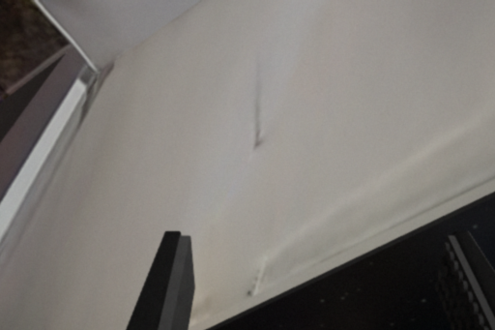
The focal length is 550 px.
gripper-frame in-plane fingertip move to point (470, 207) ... right by 10 centimeters, then down by 7 centimeters
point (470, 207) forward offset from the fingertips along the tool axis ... 12 centimeters
